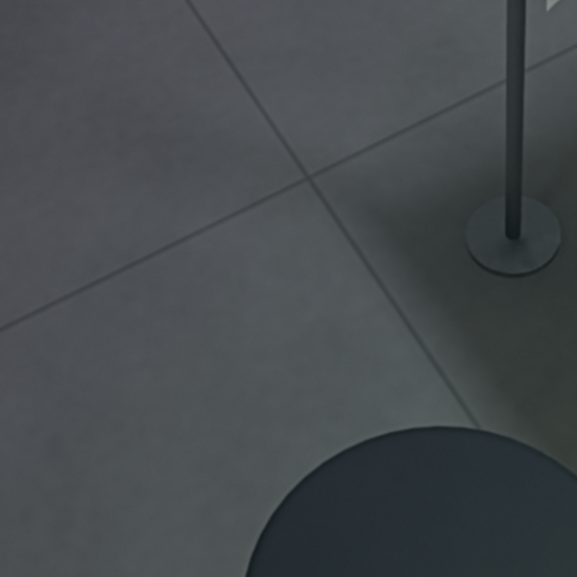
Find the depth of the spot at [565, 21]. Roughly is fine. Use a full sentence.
Along the camera's viewing axis, the spot at [565, 21] is 2.1m out.

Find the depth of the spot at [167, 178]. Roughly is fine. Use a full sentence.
Along the camera's viewing axis, the spot at [167, 178] is 2.0m out.

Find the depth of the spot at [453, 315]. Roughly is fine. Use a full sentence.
Along the camera's viewing axis, the spot at [453, 315] is 1.8m out.

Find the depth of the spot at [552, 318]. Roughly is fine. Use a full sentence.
Along the camera's viewing axis, the spot at [552, 318] is 1.8m out.

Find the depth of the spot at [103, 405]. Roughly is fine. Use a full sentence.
Along the camera's viewing axis, the spot at [103, 405] is 1.8m out.

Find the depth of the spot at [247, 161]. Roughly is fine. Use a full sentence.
Along the camera's viewing axis, the spot at [247, 161] is 2.0m out.

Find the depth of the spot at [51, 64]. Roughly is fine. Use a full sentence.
The z-distance from the camera to the spot at [51, 64] is 2.1m.

